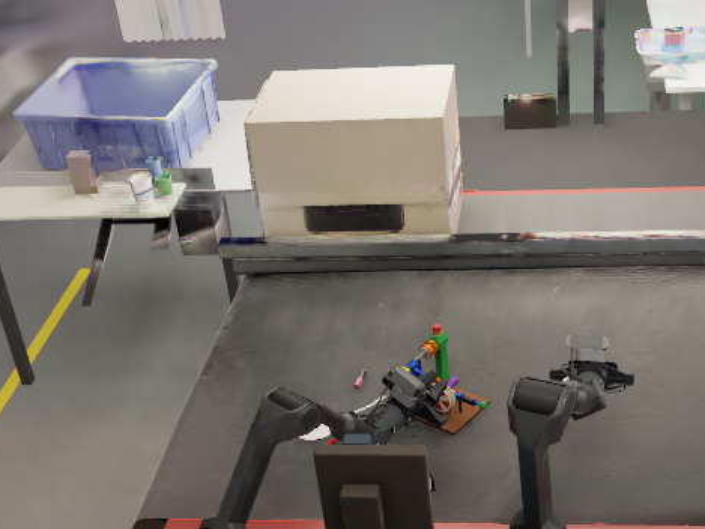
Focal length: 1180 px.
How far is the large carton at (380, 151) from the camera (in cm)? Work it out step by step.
True size ≈ 56.2 cm
Edge pixels: (248, 157), (459, 148)
Size in the image = sqrt((459 - 248)^2 + (157 - 148)^2) = 211 px
Depth = focal length * true size / size in the image = 1180 * 56.2 / 211 = 314.3 cm
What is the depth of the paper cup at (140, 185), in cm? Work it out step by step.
True size ≈ 11.2 cm
Edge pixels: (139, 172), (143, 208)
Size in the image = sqrt((143 - 139)^2 + (208 - 172)^2) = 36 px
Depth = focal length * true size / size in the image = 1180 * 11.2 / 36 = 367.1 cm
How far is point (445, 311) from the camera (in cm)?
292.5
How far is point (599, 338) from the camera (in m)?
2.253
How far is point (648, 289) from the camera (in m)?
2.932
